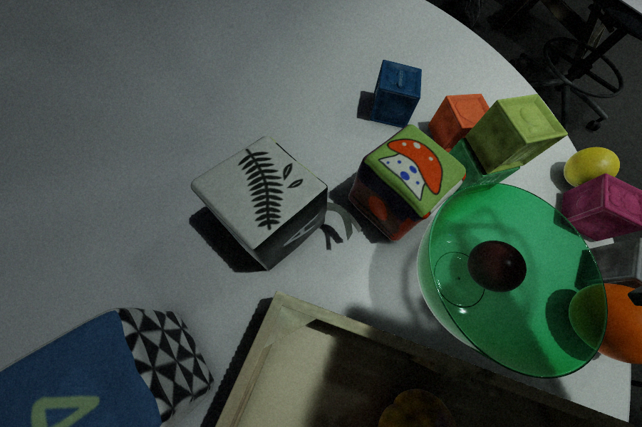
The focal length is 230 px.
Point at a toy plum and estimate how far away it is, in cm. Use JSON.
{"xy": [493, 260], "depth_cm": 22.8}
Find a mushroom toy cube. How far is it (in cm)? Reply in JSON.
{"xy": [394, 168], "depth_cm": 20.7}
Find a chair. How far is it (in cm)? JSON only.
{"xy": [608, 3], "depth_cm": 107.8}
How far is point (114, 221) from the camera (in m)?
0.234
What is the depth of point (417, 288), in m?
0.254
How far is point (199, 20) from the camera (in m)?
0.362
